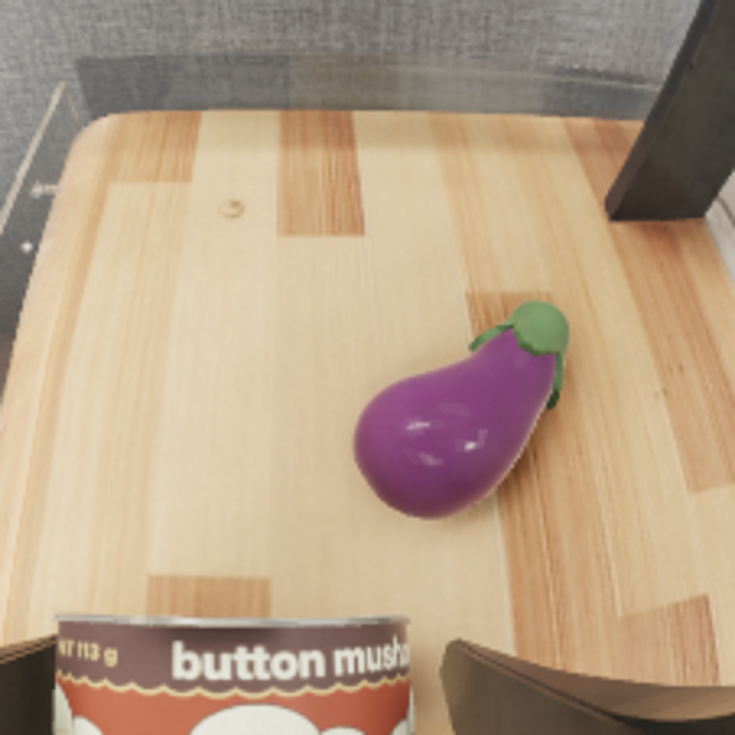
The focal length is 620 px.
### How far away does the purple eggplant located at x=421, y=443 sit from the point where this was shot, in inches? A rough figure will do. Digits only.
6

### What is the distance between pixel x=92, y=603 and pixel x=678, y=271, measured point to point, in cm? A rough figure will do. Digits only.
22

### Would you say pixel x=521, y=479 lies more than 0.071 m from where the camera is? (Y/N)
Y

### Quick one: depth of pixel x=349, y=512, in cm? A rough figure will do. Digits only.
16

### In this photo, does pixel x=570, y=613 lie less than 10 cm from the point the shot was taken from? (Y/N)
N

